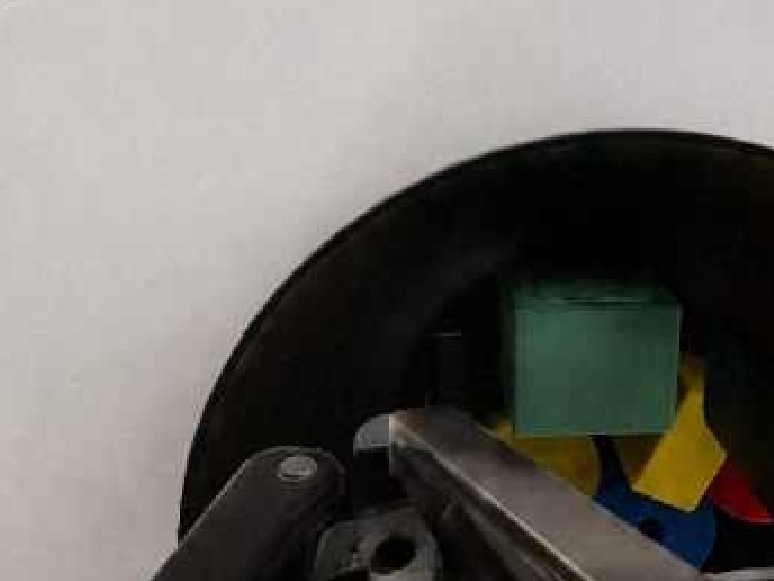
Given the gripper's current pointing direction, how far ahead of the fingertips is the green block at (x=619, y=356)? About 12 millimeters along the axis.
Given the gripper's current pointing direction, how far ahead of the fingertips is pixel (x=266, y=388)? About 17 millimeters along the axis.
Given the gripper's current pointing direction, how far ahead of the fingertips is pixel (x=592, y=379)? About 12 millimeters along the axis.
Given the gripper's current pointing direction, how far ahead of the fingertips is pixel (x=325, y=401)? About 37 millimeters along the axis.
How far across, left or right, is pixel (x=592, y=379) from the jaws? 5 millimeters to the right to line up with pixel (x=592, y=379).
Seen from my wrist camera, is pixel (x=325, y=401) above or below my line, and how far? About 26 millimeters down.
Vertical misalignment, gripper frame, to pixel (x=266, y=388): how much and which way? Jog 11 millimeters down.
For alignment with the green block at (x=619, y=356), what lateral step should the arm take? From here, 11 millimeters to the right.
